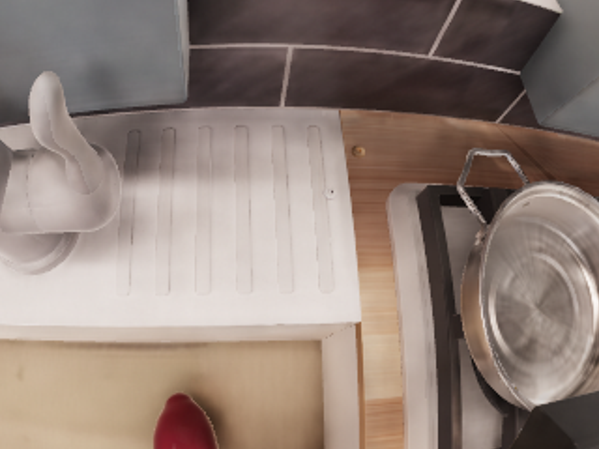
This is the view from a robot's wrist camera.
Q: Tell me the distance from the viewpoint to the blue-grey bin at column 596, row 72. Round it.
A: 14 cm
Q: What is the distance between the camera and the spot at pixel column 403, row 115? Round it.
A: 23 cm
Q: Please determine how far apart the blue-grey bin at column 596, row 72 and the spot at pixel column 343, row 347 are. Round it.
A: 18 cm
